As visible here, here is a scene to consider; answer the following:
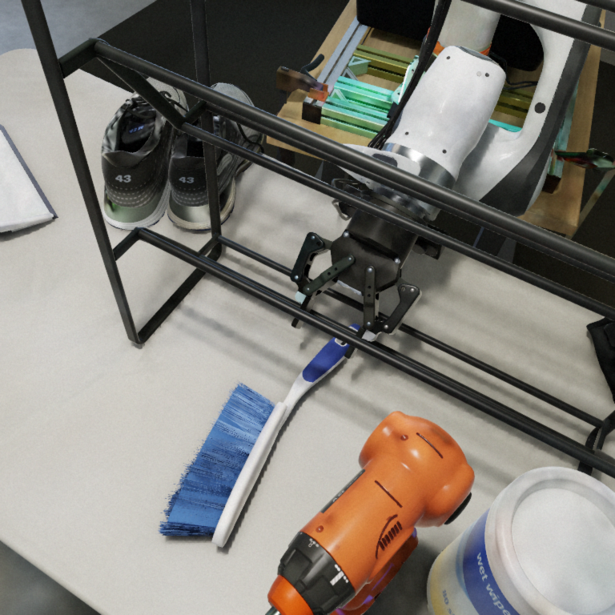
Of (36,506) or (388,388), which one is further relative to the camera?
(388,388)

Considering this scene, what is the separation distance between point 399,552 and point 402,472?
0.186 m

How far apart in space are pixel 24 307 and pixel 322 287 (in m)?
0.372

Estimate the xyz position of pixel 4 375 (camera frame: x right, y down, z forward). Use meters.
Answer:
(-0.345, 0.077, 0.675)

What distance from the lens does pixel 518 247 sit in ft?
6.615

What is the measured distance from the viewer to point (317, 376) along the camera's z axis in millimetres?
674

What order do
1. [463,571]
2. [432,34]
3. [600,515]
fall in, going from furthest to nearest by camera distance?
[432,34] → [463,571] → [600,515]

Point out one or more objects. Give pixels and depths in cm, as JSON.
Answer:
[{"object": "black wire rack", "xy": [265, 122], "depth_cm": 39.5}]

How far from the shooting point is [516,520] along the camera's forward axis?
1.374 feet

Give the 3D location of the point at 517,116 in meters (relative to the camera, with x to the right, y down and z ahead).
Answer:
(0.443, -0.403, 1.248)

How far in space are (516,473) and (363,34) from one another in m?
1.036

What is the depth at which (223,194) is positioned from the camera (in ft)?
2.656

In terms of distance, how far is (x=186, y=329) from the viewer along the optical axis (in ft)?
2.385

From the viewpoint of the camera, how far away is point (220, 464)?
0.593 m

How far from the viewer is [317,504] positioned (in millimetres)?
616

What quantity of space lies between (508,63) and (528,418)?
0.935 metres

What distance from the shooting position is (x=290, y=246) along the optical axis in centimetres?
81.6

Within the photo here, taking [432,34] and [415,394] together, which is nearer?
[415,394]
